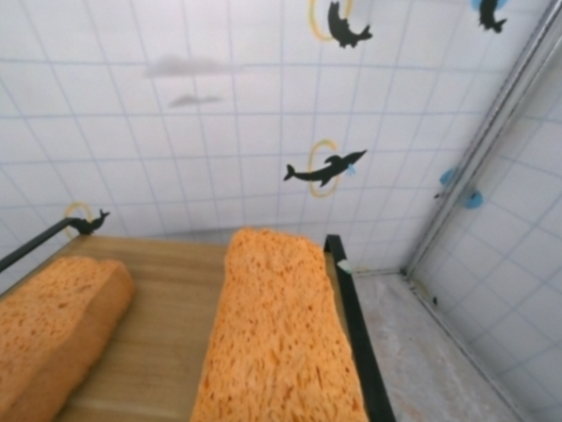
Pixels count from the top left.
**Question:** how far is the spot at pixel (446, 160) from the spot at pixel (396, 55) in real life
Answer in cm.
**Answer:** 27.2

**Question:** What is the distance between the camera and the spot at pixel (396, 55)? Answer in cm.
**Answer:** 40.0

**Question:** What's the camera-distance offset of the spot at pixel (6, 307) beyond the spot at pixel (255, 302)? Answer in cm.
**Answer:** 3.3

**Question:** When you look at this picture and think about how far things are from the camera, which would you say is nearer, the spot at pixel (446, 160) or the spot at pixel (30, 413)?
**Answer:** spot at pixel (30, 413)

**Question:** Checking: how far is the spot at pixel (115, 78) from my camera right now? Answer in cm.
**Answer:** 32.2

**Question:** Measure how far the spot at pixel (255, 302) and the spot at pixel (379, 122) are from each other. Answer in cm.
**Answer:** 46.9

